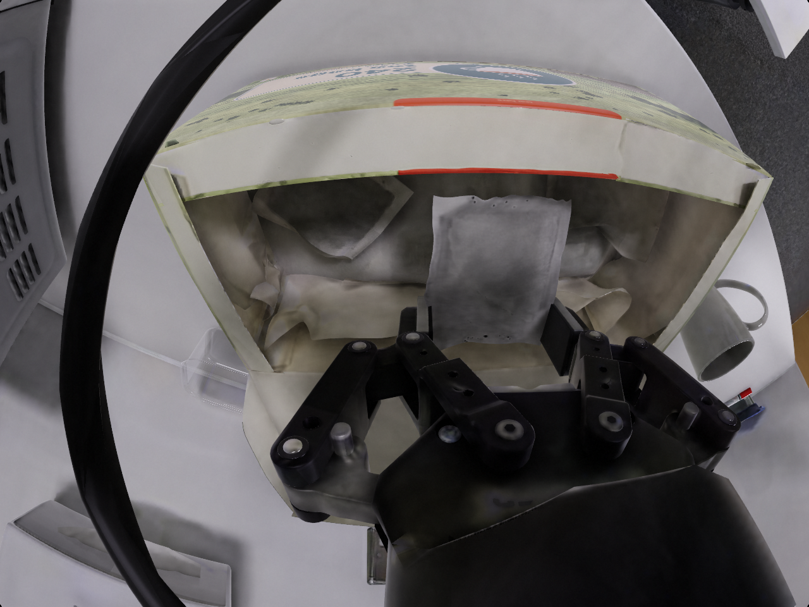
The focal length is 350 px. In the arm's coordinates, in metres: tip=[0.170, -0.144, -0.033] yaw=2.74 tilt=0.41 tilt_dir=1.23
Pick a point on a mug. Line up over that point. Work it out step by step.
Mug: at (715, 328)
Going straight down, the gripper lands at: (474, 264)
Gap right in the image ≈ 0.240 m
Gap up in the image ≈ -0.061 m
Image right, in the arm's axes = (cos(yaw), sin(yaw)) = (cos(2.74), sin(2.74)) = (-0.920, 0.391)
Image up, in the arm's axes = (-sin(yaw), cos(yaw)) = (-0.391, -0.920)
Move = gap right × image right + gap up × image up = 0.240 × (-0.920, 0.391) + (-0.061) × (-0.391, -0.920) = (-0.197, 0.150) m
Target = tip + move = (0.170, -0.144) + (-0.197, 0.150) = (-0.027, 0.006) m
Length of the move = √((-0.197)² + 0.150²) = 0.248 m
Lined up before moving (within 0.02 m)? 0.248 ≥ 0.02, so no
